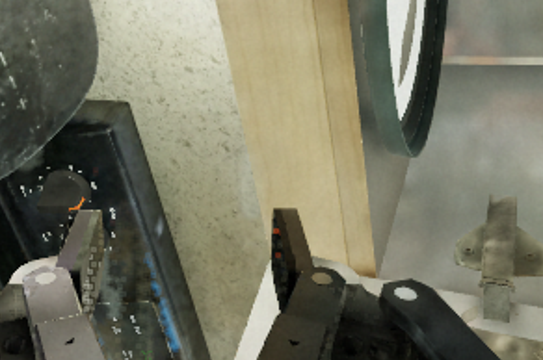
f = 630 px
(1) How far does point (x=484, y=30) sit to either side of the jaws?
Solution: Right: 0.255 m.
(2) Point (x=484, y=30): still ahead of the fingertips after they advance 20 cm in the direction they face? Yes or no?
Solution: Yes.
